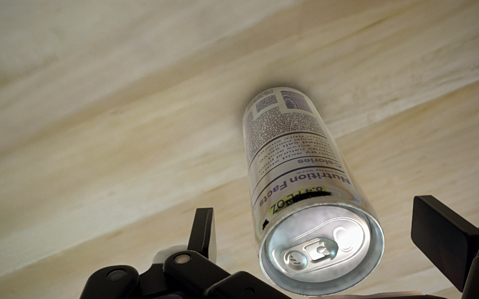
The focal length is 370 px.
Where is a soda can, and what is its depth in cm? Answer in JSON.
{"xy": [305, 183], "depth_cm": 14.7}
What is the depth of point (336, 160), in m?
0.167
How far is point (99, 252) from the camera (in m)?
0.320
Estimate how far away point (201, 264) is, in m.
0.107
